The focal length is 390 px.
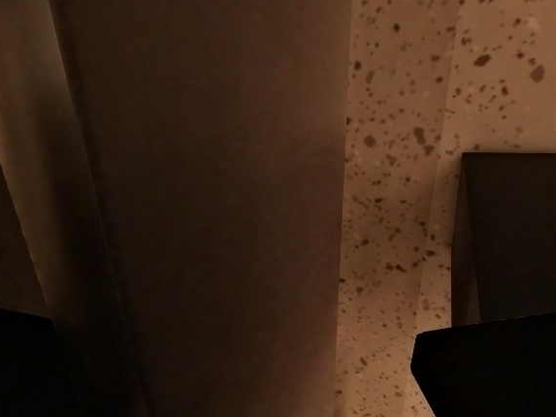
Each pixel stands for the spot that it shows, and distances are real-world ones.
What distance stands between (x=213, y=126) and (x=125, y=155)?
0.023m

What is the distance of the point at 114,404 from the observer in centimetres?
6.2

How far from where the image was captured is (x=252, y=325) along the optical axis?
0.317 ft

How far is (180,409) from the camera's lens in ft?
0.223

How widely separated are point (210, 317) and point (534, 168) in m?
0.450

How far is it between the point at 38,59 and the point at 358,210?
0.557m

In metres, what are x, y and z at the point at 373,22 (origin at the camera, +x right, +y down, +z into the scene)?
(0.111, -0.221, 0.479)

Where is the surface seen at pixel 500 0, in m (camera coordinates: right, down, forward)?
(0.229, -0.217, 0.432)

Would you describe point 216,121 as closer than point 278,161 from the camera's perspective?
Yes

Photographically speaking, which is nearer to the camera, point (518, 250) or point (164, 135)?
point (164, 135)

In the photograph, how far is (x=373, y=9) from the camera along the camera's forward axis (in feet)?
1.554

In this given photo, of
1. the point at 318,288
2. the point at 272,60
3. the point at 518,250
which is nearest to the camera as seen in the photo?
the point at 272,60

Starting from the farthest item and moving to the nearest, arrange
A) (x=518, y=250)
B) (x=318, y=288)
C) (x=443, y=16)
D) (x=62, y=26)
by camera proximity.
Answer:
1. (x=443, y=16)
2. (x=518, y=250)
3. (x=318, y=288)
4. (x=62, y=26)

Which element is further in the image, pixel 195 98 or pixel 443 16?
pixel 443 16

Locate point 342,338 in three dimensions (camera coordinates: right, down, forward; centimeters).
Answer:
(10.8, 22.6, 68.0)

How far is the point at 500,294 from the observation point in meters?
0.234

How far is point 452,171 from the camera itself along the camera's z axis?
51.3 centimetres

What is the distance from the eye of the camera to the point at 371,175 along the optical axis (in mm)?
551

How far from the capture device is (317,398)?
192 mm

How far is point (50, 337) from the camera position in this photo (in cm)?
6.1

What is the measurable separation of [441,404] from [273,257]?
51 millimetres

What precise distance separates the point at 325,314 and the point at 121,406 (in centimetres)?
13.2
